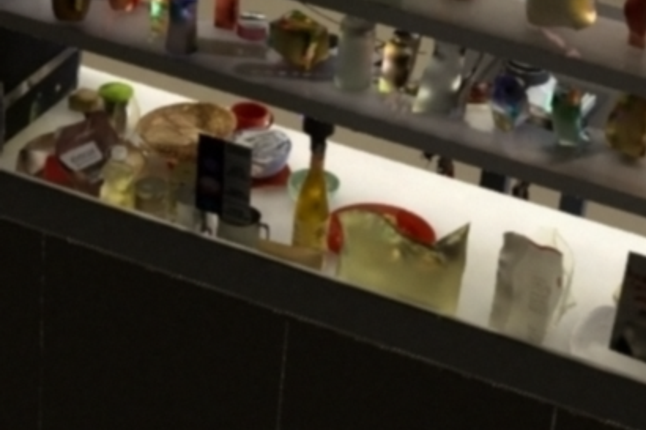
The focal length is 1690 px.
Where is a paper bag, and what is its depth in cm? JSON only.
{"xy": [530, 307], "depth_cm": 334.6}
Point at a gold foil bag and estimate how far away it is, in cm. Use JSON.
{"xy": [363, 262], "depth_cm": 342.0}
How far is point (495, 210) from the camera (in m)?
3.962
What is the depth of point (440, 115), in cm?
331.0
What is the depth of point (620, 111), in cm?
320.3
